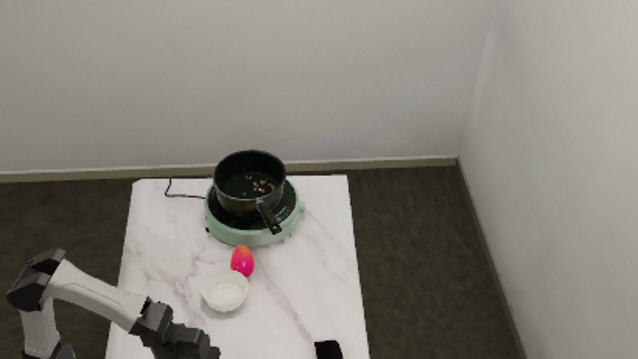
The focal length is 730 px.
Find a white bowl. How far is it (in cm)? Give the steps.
Location: (223, 289)
Opposite edges: (201, 291), (247, 291)
Span in the image = 247 - 201 = 46 px
True span ≈ 12.0 cm
Distance from the camera = focal length * true span / span in the image = 730 * 12.0 / 46 = 190.4 cm
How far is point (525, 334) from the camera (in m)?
2.674
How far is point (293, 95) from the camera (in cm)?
302.0
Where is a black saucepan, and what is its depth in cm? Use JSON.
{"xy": [260, 204], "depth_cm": 195.1}
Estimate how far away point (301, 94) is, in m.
3.019
